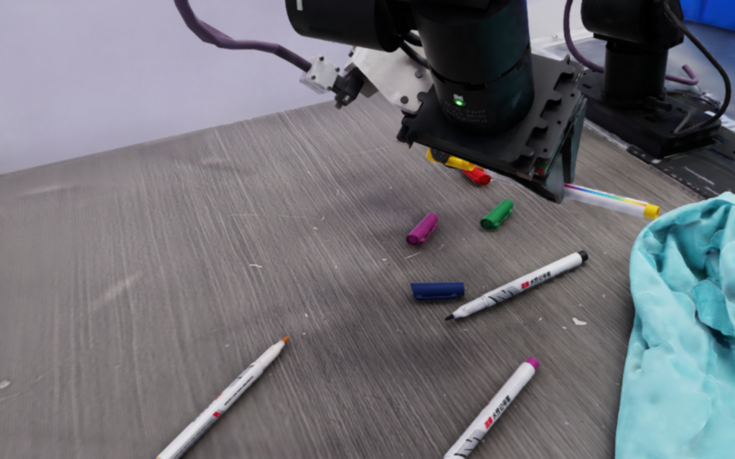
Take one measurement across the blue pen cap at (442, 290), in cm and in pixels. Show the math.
Physical size: about 4.0 cm
Endpoints: (412, 292), (464, 290)
Apparent size = sqrt((464 - 412)^2 + (292 - 290)^2) = 52 px
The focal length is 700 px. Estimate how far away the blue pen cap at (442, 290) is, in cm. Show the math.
Depth = focal length * physical size / apparent size = 700 * 4.0 / 52 = 53.8 cm
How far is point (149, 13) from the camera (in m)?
0.854
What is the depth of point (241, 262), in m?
0.618
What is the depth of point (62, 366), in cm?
52.5
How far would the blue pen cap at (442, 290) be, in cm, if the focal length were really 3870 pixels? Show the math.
Depth = focal length * physical size / apparent size = 3870 * 4.0 / 52 = 297.7 cm
